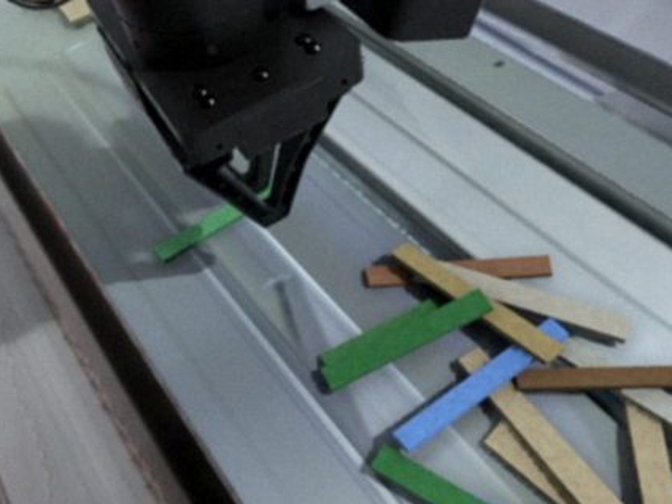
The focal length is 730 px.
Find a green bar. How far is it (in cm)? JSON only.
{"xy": [345, 368], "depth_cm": 30.9}
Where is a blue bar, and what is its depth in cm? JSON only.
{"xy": [499, 371], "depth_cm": 29.5}
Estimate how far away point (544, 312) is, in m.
0.31
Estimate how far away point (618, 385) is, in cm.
28.1
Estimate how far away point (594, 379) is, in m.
0.28
